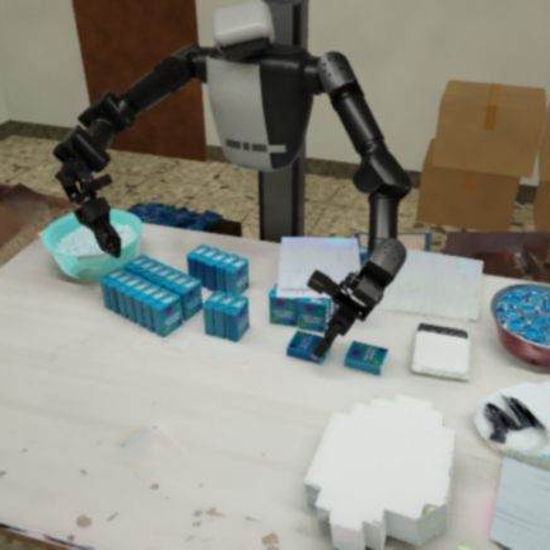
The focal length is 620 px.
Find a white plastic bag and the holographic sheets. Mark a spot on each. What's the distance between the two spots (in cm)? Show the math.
White plastic bag: pixel (535, 437), depth ≈ 137.0 cm
Holographic sheets: pixel (451, 294), depth ≈ 192.1 cm
Offset in the image plane ≈ 30.4 cm
Depth offset = 192.1 - 137.0 = 55.1 cm
Total distance = sqrt(offset in the image plane^2 + depth offset^2) = sqrt(30.4^2 + 55.1^2) = 62.9 cm
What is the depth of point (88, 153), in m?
1.72
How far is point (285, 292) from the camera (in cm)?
175.4
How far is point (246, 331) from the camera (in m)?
1.76
